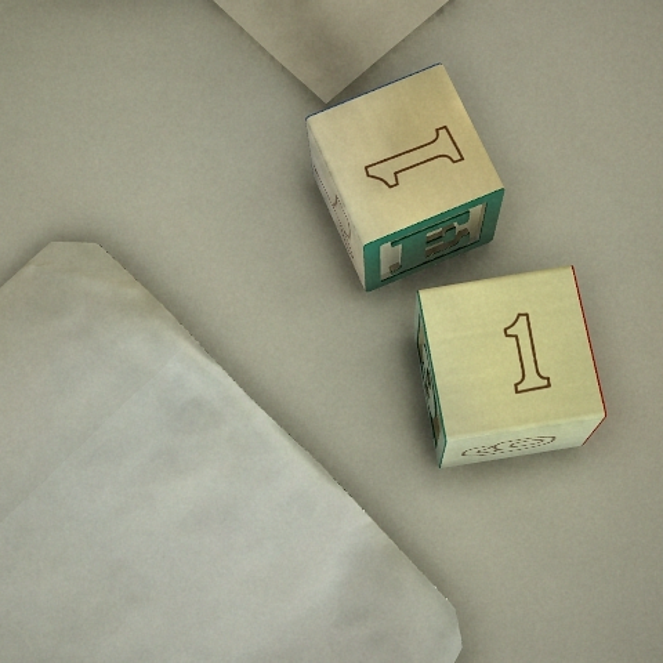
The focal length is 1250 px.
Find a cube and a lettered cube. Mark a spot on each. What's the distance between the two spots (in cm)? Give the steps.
Cube: pixel (499, 375), depth ≈ 23.1 cm
Lettered cube: pixel (372, 145), depth ≈ 24.5 cm
Offset across the image ≈ 5.0 cm
Depth offset = 24.5 - 23.1 = 1.4 cm
Total distance = sqrt(offset across the image^2 + depth offset^2) = sqrt(5.0^2 + 1.4^2) = 5.2 cm
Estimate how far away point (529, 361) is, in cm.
23.1
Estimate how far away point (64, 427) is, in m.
0.260
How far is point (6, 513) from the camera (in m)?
0.256
